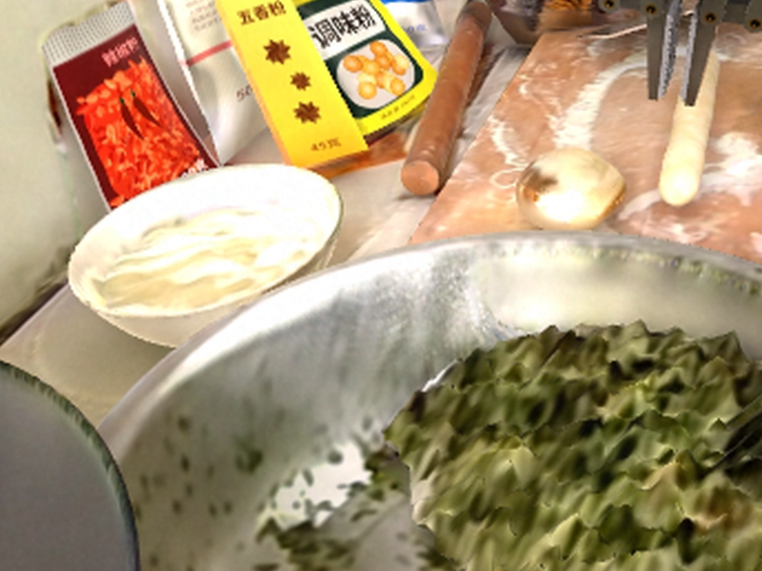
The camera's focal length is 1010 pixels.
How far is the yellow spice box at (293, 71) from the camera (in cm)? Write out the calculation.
Physical size: about 5.9 cm
Edges: (252, 92), (320, 58)
Size in the image = sqrt((320 - 252)^2 + (92 - 58)^2) = 76 px
Depth = focal length * physical size / size in the image = 1010 * 5.9 / 76 = 78.4 cm
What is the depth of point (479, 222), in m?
0.66
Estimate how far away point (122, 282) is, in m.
0.67
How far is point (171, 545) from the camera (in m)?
0.45
